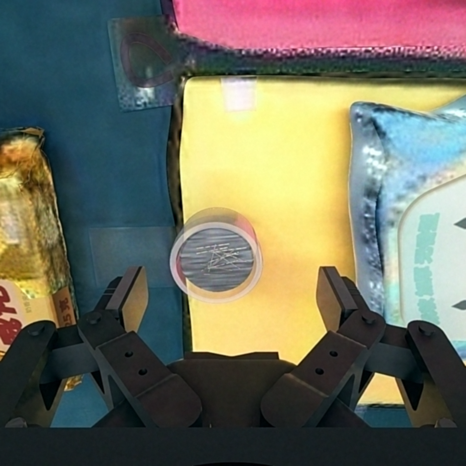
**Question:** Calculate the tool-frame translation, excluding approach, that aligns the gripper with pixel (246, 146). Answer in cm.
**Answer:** 1.0 centimetres right, 5.0 centimetres up

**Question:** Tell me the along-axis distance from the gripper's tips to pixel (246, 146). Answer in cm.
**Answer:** 8.9 centimetres

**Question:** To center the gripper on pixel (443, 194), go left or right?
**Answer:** Right

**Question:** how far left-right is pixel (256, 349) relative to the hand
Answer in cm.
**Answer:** 2.1 centimetres right

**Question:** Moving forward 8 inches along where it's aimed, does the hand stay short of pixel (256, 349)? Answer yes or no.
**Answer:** No

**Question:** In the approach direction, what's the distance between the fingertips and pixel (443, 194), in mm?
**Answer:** 31 millimetres

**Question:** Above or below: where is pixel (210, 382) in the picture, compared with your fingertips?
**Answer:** Below

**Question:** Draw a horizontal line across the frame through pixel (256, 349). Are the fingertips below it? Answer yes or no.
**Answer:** No

